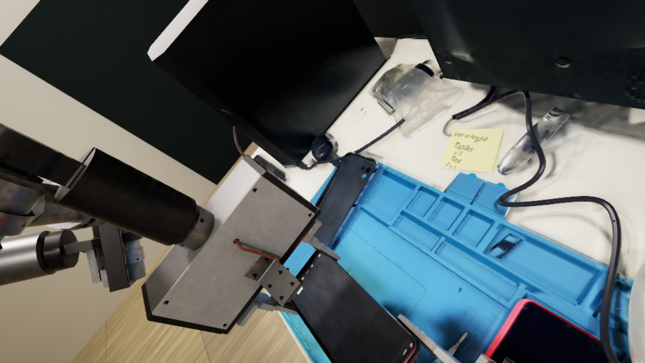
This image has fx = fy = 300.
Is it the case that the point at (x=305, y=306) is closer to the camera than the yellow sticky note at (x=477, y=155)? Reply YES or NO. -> YES
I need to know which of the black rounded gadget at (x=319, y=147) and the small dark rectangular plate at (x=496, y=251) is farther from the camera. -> black rounded gadget
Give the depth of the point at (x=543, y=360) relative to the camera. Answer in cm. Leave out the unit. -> 28.5
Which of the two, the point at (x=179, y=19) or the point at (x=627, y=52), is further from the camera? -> point at (x=179, y=19)
